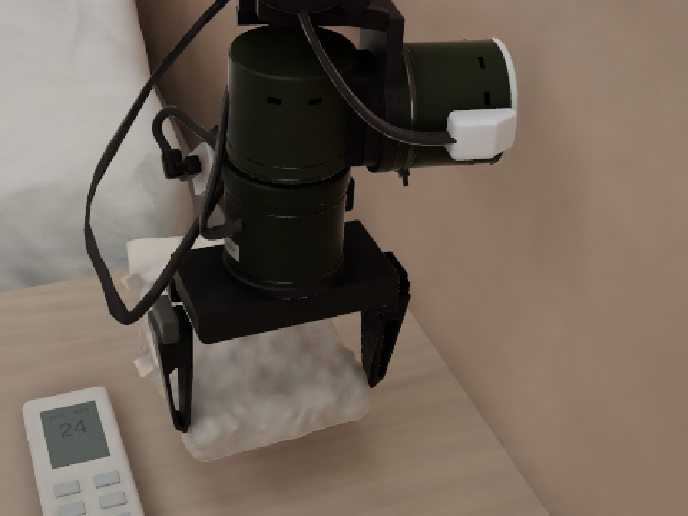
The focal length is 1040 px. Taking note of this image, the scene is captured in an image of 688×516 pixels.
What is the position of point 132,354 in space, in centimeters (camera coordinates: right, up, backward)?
(-14.2, -6.5, -69.8)

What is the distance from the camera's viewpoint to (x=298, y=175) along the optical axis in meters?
0.448

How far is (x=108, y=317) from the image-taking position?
2.391 feet

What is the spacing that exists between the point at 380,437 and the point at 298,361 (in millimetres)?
103

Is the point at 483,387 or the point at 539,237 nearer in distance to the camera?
the point at 539,237

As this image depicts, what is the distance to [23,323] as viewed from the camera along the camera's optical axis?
2.359 feet

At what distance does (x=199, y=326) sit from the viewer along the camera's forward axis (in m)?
0.478

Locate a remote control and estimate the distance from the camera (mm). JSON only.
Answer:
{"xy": [80, 433], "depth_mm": 610}

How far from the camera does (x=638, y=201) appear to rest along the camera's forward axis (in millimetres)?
471

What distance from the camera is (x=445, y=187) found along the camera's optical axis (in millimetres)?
661

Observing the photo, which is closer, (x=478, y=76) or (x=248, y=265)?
(x=478, y=76)

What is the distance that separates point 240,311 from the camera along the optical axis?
1.583ft

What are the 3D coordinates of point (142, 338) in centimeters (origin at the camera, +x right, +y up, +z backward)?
(-11.6, -4.7, -60.1)

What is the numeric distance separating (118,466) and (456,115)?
29.1 cm

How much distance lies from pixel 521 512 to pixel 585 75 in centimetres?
25.9

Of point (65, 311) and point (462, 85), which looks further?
point (65, 311)

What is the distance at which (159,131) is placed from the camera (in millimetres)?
554

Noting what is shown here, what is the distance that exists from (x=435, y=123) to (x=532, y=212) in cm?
13.5
